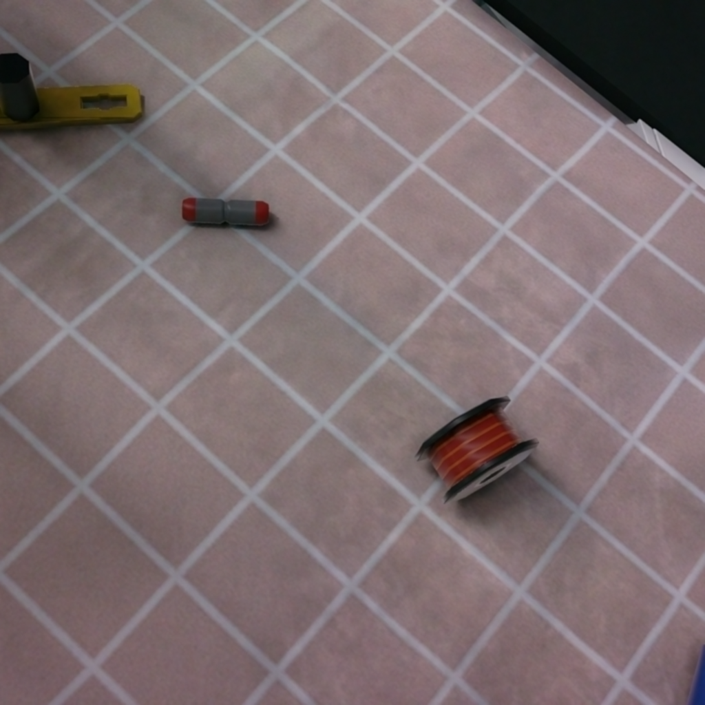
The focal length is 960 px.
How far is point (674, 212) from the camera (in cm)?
42.8
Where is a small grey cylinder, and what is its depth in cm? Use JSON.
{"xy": [222, 210], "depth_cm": 38.7}
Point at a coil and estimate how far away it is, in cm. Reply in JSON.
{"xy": [457, 445], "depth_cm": 33.7}
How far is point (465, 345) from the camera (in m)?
0.39
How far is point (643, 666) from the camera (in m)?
0.35
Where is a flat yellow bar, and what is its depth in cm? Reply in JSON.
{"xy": [60, 111], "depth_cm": 40.2}
